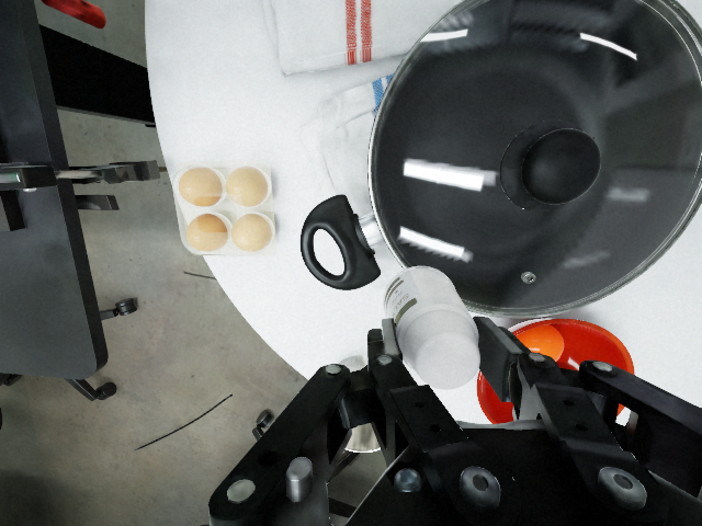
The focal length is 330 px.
The camera sees the desk chair seen at (80, 385) at a depth of 1252 mm.
The camera sees the black pot seen at (362, 261) at a depth of 282 mm.
The camera sees the white salt shaker seen at (451, 330) at a depth of 135 mm.
